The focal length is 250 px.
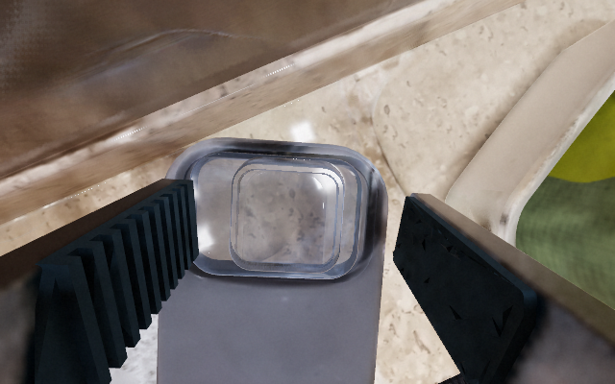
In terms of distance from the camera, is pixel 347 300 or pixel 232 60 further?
pixel 232 60

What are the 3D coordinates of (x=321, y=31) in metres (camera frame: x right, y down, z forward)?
(0.009, -0.107, 0.166)

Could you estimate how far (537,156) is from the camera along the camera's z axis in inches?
6.82

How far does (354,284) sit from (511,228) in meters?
0.129

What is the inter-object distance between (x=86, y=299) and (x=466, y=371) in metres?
0.062

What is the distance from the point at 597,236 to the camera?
0.139m

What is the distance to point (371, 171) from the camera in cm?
10.4

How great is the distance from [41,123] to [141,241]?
0.149 m

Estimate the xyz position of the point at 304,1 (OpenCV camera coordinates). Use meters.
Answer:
(-0.002, -0.099, 0.130)

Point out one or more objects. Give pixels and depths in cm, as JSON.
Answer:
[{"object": "translucent rounded rectangular cap", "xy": [281, 214], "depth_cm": 8.5}]

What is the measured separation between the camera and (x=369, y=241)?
106 mm

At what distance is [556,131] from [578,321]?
21.0cm

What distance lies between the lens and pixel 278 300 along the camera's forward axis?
0.106 m

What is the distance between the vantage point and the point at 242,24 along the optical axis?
0.417 ft

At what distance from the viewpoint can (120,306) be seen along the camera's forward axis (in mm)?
44

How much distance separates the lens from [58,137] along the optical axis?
157 millimetres

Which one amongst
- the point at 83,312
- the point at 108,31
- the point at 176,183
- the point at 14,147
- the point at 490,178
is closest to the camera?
the point at 83,312

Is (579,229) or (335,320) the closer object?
(335,320)
